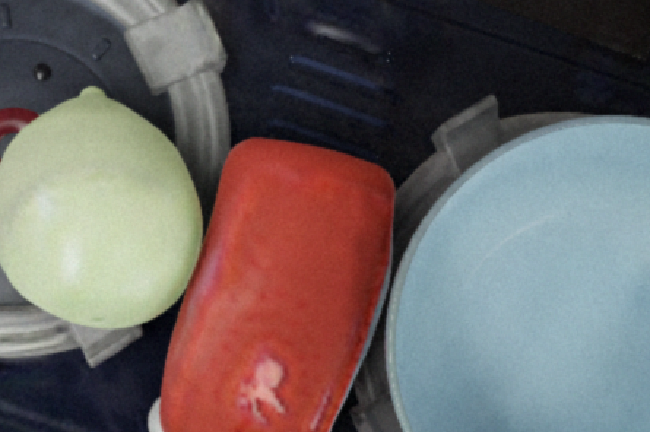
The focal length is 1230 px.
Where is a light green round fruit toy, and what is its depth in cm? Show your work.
Pixel: (129, 199)
Opposite edges: (4, 154), (189, 279)
Apparent span = √((189 − 4)² + (279 − 154)²) = 223 px
Physical span ≈ 3.6 cm
Distance = focal length × physical span ÷ apparent span = 1230 × 3.6 ÷ 223 = 19.9 cm
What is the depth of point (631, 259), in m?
0.22
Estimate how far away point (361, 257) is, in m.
0.20
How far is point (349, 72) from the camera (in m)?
0.23
